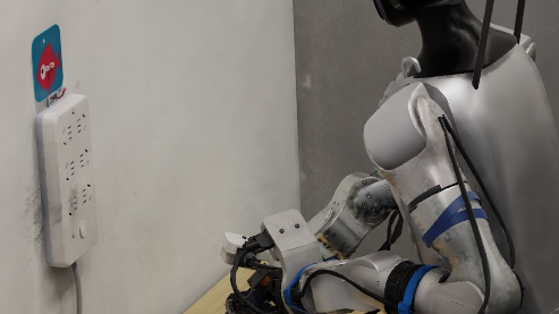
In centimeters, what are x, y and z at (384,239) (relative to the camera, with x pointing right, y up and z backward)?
(14.0, -11.0, -448.9)

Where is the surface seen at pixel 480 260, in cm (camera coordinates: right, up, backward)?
(20.3, -10.4, -341.2)

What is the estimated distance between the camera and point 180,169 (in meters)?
4.094

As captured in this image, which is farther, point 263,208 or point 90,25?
point 263,208

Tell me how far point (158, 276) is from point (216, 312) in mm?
97

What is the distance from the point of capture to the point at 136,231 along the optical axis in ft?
13.061

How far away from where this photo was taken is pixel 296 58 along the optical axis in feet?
14.535

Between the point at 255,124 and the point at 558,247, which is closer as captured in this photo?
the point at 558,247

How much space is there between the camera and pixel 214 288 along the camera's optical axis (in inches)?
164.76

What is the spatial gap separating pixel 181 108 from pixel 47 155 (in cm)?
41.4

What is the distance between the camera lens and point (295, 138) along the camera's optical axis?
175.37 inches

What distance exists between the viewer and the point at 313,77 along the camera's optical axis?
4434mm

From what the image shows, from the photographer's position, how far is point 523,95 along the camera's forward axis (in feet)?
11.739

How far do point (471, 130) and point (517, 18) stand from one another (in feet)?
0.598

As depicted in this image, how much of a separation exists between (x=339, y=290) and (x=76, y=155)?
37.9 cm

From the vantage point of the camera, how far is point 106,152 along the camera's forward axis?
388.1cm

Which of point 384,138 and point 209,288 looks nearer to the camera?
point 384,138

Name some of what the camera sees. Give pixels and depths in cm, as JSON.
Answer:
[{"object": "white power strip", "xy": [62, 215], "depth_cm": 371.7}]
